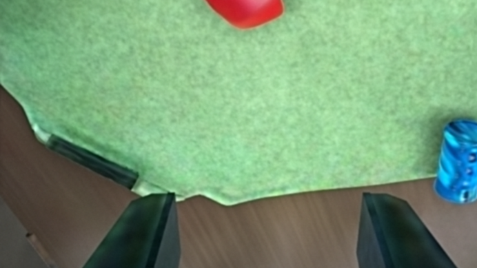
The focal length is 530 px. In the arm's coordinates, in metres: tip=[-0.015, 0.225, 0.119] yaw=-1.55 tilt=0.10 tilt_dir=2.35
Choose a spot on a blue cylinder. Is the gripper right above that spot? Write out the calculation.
Blue cylinder: at (468, 154)
Going straight down, the gripper lands at: (285, 47)
Error right in the image ≈ 0.087 m
Error up in the image ≈ -0.042 m
Image right, in the arm's axes = (cos(yaw), sin(yaw)) = (cos(-1.55), sin(-1.55)) = (0.021, -1.000)
Image up, in the arm's axes = (-sin(yaw), cos(yaw)) = (1.000, 0.021)
Move = error right × image right + error up × image up = 0.087 × (0.021, -1.000) + (-0.042) × (1.000, 0.021) = (-0.040, -0.088) m
Goal = tip + move = (-0.015, 0.225) + (-0.040, -0.088) = (-0.055, 0.137) m
Length of the move = √((-0.040)² + (-0.088)²) = 0.097 m
Lined up (within 0.02 m)? 0.097 ≥ 0.02, so no
